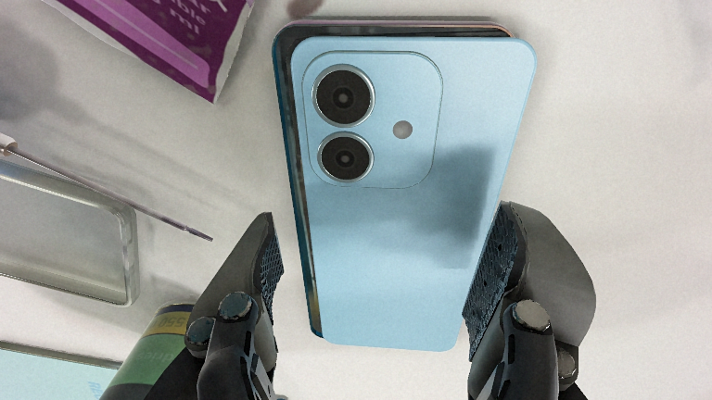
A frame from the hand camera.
Operator: I want to know how far point (413, 168) is from the camera. Reply in plain English.
Robot: In camera coordinates, point (413, 168) has a depth of 121 mm.
Operator: Between point (362, 341) and the light blue back cover at (369, 125), which is further from where the shot was taken? Reply in plain English.
Robot: Between the light blue back cover at (369, 125) and point (362, 341), the more distant from the lens is point (362, 341).
Operator: Check whether the distance from the camera to point (105, 10) is below 60 mm. (Y/N)
Robot: N
Operator: what depth is point (329, 310) at
Reply in plain English.
Robot: Measured from the camera, point (329, 310) is 176 mm away.
Operator: How far apart, point to point, are point (362, 341) and point (237, 361)? Reply in plain English.
Robot: The distance of point (362, 341) from point (237, 361) is about 134 mm.
